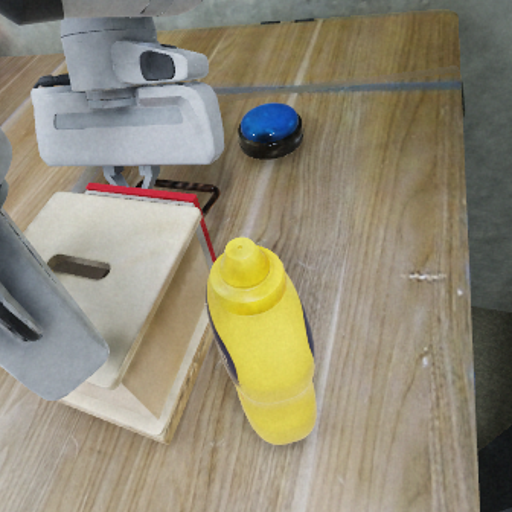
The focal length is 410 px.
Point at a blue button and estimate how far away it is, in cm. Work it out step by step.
Location: (281, 128)
Edges: (237, 139), (302, 123)
Apparent size = √((302 - 237)² + (139 - 123)²) = 67 px
True size ≈ 8.4 cm
Distance from the camera = focal length · true size / apparent size = 410 · 8.4 / 67 = 51.4 cm
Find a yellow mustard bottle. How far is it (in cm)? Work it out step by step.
Location: (279, 345)
Edges: (227, 368), (313, 339)
Apparent size = √((313 - 227)² + (368 - 339)²) = 91 px
True size ≈ 5.1 cm
Distance from the camera = focal length · true size / apparent size = 410 · 5.1 / 91 = 23.0 cm
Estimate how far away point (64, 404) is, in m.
0.381
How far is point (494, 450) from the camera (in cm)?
88.6
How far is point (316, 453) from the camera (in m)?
0.312
